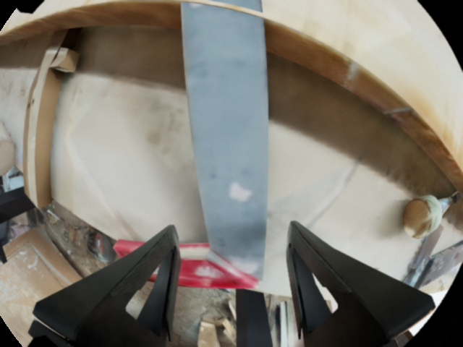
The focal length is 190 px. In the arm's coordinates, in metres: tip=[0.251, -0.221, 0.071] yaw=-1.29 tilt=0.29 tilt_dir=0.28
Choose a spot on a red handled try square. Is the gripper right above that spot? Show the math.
Red handled try square: pixel (223, 172)
Where the gripper would land: (231, 223)
Error right in the picture ≈ -0.002 m
Error up in the picture ≈ 0.034 m
Picture right, in the arm's axes = (cos(yaw), sin(yaw)) = (cos(-1.29), sin(-1.29)) = (0.277, -0.961)
Picture up, in the arm's axes = (-sin(yaw), cos(yaw)) = (0.961, 0.277)
Move = error right · picture right + error up · picture up = -0.002 · (0.277, -0.961) + 0.034 · (0.961, 0.277) = (0.032, 0.011) m
Target = tip + move = (0.251, -0.221) + (0.032, 0.011) = (0.283, -0.210) m
Length of the move = √(0.032² + 0.011²) = 0.034 m
Lined up (within 0.02 m)? 0.034 ≥ 0.02, so no
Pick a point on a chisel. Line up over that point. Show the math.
Chisel: pixel (420, 209)
Where the gripper would land: (231, 223)
Error right in the picture ≈ 0.182 m
Error up in the picture ≈ -0.012 m, after correcting for the viewing angle (in raw pixels, the point is above the landing spot)
Picture right, in the arm's axes = (cos(yaw), sin(yaw)) = (cos(-1.29), sin(-1.29)) = (0.277, -0.961)
Picture up, in the arm's axes = (-sin(yaw), cos(yaw)) = (0.961, 0.277)
Move = error right · picture right + error up · picture up = 0.182 · (0.277, -0.961) + (-0.012) · (0.961, 0.277) = (0.039, -0.178) m
Target = tip + move = (0.251, -0.221) + (0.039, -0.178) = (0.290, -0.399) m
Length of the move = √(0.039² + (-0.178)²) = 0.182 m
Lined up before moving (within 0.02 m)? 0.182 ≥ 0.02, so no
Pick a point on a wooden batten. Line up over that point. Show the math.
Wooden batten: pixel (40, 179)
Where the gripper would land: (231, 223)
Error right in the picture ≈ -0.186 m
Error up in the picture ≈ 0.032 m
Picture right, in the arm's axes = (cos(yaw), sin(yaw)) = (cos(-1.29), sin(-1.29)) = (0.277, -0.961)
Picture up, in the arm's axes = (-sin(yaw), cos(yaw)) = (0.961, 0.277)
Move = error right · picture right + error up · picture up = -0.186 · (0.277, -0.961) + 0.032 · (0.961, 0.277) = (-0.021, 0.188) m
Target = tip + move = (0.251, -0.221) + (-0.021, 0.188) = (0.230, -0.033) m
Length of the move = √((-0.021)² + 0.188²) = 0.189 m
Lined up before moving (within 0.02 m)? 0.189 ≥ 0.02, so no
